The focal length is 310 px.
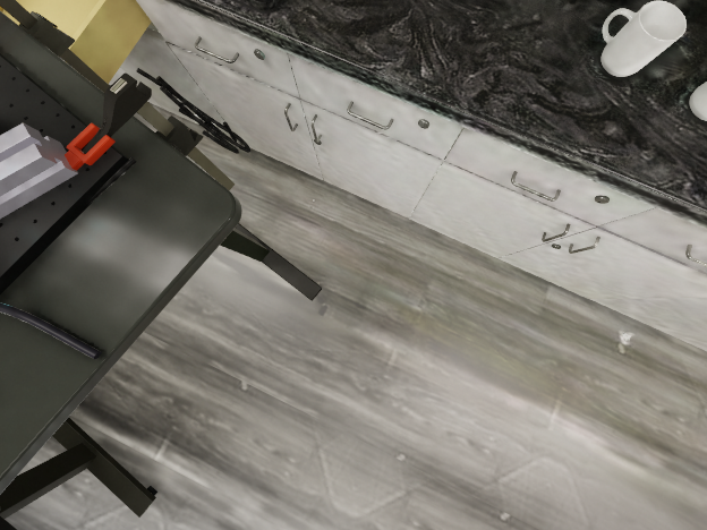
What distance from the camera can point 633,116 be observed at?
0.55 metres

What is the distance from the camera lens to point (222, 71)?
82.9cm

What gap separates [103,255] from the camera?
1.171 ft

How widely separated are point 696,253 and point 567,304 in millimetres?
756

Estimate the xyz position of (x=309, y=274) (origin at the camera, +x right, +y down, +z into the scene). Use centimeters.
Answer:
(-18.9, 3.9, 140.5)

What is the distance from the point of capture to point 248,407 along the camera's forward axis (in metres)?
1.35

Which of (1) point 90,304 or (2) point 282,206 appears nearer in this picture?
(1) point 90,304

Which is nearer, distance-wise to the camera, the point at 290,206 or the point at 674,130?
the point at 674,130

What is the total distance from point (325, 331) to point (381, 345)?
0.805ft

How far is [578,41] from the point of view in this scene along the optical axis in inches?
22.20

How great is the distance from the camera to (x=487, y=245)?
1187mm

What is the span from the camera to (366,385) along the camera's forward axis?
1350 millimetres

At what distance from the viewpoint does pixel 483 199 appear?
859 millimetres

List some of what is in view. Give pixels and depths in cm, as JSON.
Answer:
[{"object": "cabinet door", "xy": [483, 213], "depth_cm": 94.1}, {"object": "white mug", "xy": [664, 30], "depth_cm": 49.8}]

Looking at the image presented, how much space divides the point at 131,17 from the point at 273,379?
1259 mm

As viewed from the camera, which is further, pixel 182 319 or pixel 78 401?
pixel 182 319

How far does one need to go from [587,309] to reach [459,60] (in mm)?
1291

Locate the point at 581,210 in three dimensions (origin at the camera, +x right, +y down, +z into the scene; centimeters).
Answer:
(52.8, -12.7, 69.9)
